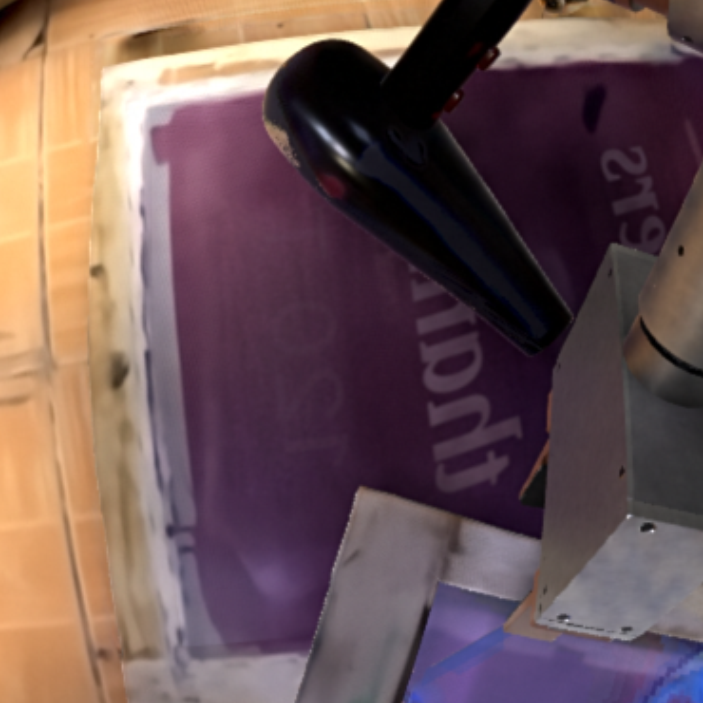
### The point at (219, 132) is how far from the camera (inches)? Tell me briefly.
Roughly 19.0 inches.

### Distance, the black hair dryer seen at (308, 107) to the point at (219, 132) (inches)? Answer in a sentence.
The distance is about 4.7 inches.

### Give the 3D distance separating the point at (31, 0) and the point at (635, 398). Give it in inches. Tell me briefly.
Looks like 26.4 inches.

### quick q: the point at (31, 0) farther from cam than the point at (316, 494)?
Yep

### From the camera's point of view, which is nearer: the point at (536, 546) or the black hair dryer seen at (308, 107)? Answer in a sentence.
It's the point at (536, 546).

### which one is more distant the point at (635, 398) or the point at (272, 352)
Answer in a sentence.
I think the point at (272, 352).

